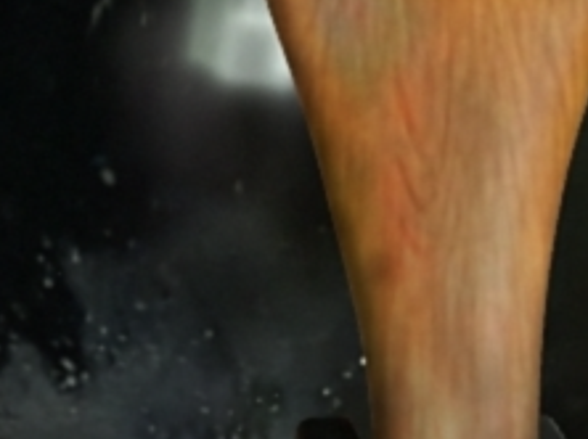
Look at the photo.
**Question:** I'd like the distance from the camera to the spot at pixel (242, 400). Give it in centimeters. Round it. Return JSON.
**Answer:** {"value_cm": 42}

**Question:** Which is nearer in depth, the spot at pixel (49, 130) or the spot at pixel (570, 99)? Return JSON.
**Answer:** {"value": "spot at pixel (570, 99)"}

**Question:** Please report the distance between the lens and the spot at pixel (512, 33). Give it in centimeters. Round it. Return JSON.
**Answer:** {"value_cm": 16}

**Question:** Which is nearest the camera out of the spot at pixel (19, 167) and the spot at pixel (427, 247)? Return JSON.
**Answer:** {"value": "spot at pixel (427, 247)"}

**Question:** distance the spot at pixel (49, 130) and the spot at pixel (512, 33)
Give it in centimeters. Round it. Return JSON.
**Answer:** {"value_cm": 25}

